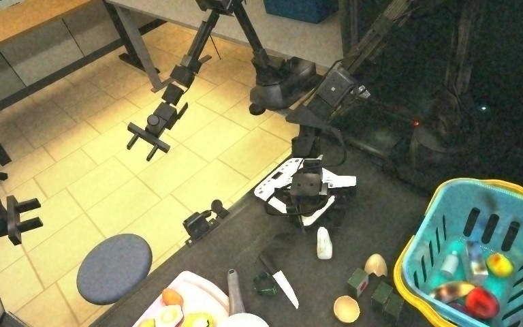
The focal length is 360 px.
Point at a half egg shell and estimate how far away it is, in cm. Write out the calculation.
Position in the image: (342, 310)
Endpoints: (334, 313), (358, 305)
Span in the image = sqrt((358 - 334)^2 + (313 - 305)^2) = 25 px
Actual span ≈ 4.3 cm
Distance = focal length * actual span / span in the image = 360 * 4.3 / 25 = 61.9 cm
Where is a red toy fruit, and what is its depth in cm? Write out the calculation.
Position in the image: (481, 302)
Endpoints: (474, 314), (491, 292)
Span in the image = sqrt((491 - 474)^2 + (314 - 292)^2) = 28 px
Actual span ≈ 4.4 cm
Distance = focal length * actual span / span in the image = 360 * 4.4 / 28 = 56.6 cm
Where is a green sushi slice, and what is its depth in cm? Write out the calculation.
Position in the image: (358, 276)
Endpoints: (350, 293), (365, 271)
Span in the image = sqrt((365 - 350)^2 + (293 - 271)^2) = 27 px
Actual span ≈ 4.9 cm
Distance = focal length * actual span / span in the image = 360 * 4.9 / 27 = 65.3 cm
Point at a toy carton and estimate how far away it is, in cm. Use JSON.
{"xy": [472, 276], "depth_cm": 59.8}
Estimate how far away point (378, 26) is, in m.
0.549
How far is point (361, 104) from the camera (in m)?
1.045
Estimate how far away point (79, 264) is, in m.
1.803
